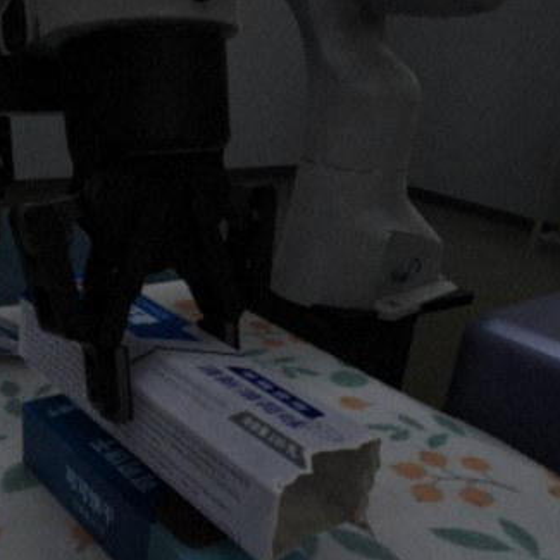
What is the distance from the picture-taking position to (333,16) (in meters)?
0.730

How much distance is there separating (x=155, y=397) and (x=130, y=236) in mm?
72

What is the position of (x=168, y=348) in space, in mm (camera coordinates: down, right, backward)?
(33, -53, -350)

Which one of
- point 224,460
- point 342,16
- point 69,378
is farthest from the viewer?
point 342,16

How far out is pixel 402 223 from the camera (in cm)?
78.6

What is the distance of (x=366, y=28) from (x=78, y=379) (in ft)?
1.695

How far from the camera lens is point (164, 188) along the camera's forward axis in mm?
341

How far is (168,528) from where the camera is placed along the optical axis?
337 millimetres

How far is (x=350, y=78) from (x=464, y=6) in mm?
110

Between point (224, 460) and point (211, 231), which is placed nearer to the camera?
point (224, 460)

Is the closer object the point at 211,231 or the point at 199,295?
the point at 211,231

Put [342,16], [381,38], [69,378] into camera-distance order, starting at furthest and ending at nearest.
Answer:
[381,38]
[342,16]
[69,378]

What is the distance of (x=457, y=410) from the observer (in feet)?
2.499

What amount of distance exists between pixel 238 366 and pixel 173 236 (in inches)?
2.66

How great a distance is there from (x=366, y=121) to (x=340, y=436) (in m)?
0.484

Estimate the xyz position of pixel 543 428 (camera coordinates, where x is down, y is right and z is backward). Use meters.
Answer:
(0.137, 0.240, -0.695)

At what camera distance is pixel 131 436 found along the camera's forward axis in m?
0.343

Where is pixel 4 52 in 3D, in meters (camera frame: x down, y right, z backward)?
(-0.113, -0.138, -0.374)

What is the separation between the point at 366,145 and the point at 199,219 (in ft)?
1.376

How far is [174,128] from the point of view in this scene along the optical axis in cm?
31.3

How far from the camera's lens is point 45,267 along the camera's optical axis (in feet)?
0.991

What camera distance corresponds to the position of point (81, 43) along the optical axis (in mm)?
310
